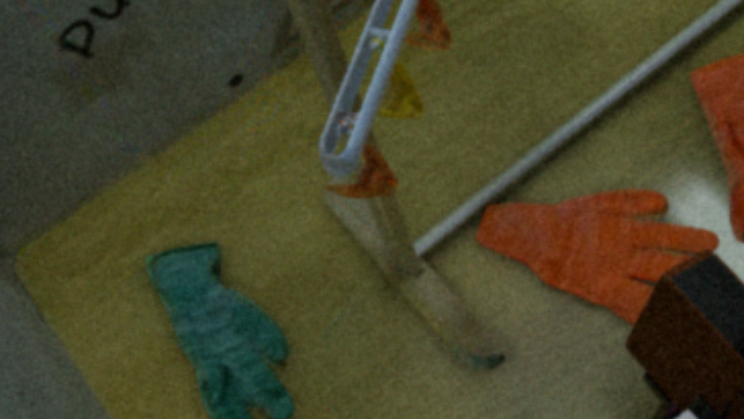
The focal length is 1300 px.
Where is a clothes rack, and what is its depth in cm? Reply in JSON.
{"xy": [368, 229], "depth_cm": 106.8}
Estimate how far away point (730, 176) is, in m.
1.04
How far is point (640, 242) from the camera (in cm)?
103.2
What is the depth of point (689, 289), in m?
0.83
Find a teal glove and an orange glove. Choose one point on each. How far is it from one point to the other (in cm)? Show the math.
Teal glove: at (227, 356), depth ≈ 103.5 cm
Orange glove: at (597, 262), depth ≈ 102.6 cm
Offset in the image plane ≈ 30.4 cm
Depth offset = 103.5 - 102.6 = 0.9 cm
Straight-line distance = sqrt(offset in the image plane^2 + depth offset^2) = sqrt(30.4^2 + 0.9^2) = 30.4 cm
